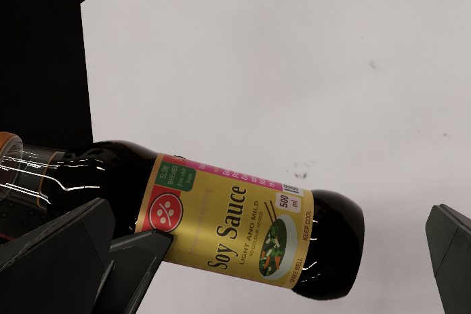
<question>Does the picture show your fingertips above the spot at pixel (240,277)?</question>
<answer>Yes.</answer>
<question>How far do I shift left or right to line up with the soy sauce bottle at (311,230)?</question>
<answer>Should be 2.4 centimeters right.</answer>
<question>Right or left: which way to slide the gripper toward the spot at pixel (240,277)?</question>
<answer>Confirmed: left.</answer>
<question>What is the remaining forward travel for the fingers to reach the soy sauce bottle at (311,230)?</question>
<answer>I'd say 8.1 centimeters.</answer>
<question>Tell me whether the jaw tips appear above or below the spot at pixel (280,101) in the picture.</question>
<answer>The jaw tips appear below the spot at pixel (280,101) in the picture.</answer>
